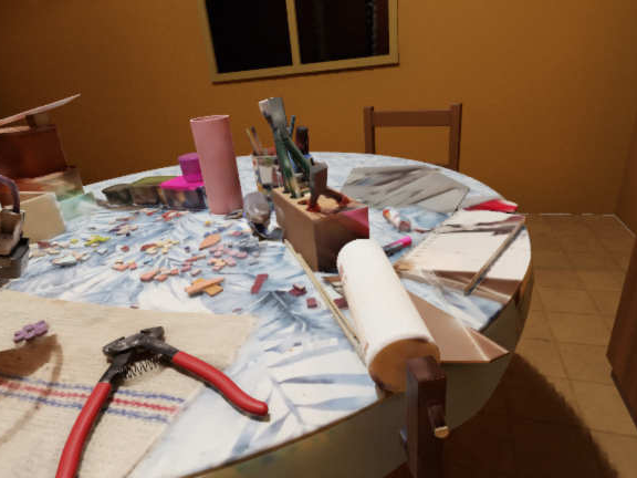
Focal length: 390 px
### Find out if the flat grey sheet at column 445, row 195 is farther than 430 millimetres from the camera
yes

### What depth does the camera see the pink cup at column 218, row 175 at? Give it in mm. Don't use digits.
seven hundred sixty-nine millimetres

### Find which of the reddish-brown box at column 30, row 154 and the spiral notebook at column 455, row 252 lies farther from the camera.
the reddish-brown box

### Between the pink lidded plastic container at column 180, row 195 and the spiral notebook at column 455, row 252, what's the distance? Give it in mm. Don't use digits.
five hundred ninety-one millimetres

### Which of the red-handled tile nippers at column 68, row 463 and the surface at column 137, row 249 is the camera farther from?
the surface at column 137, row 249

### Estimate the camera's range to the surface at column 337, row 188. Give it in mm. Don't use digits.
nine hundred three millimetres

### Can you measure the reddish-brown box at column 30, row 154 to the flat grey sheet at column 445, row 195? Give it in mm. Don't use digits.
eight hundred sixty millimetres

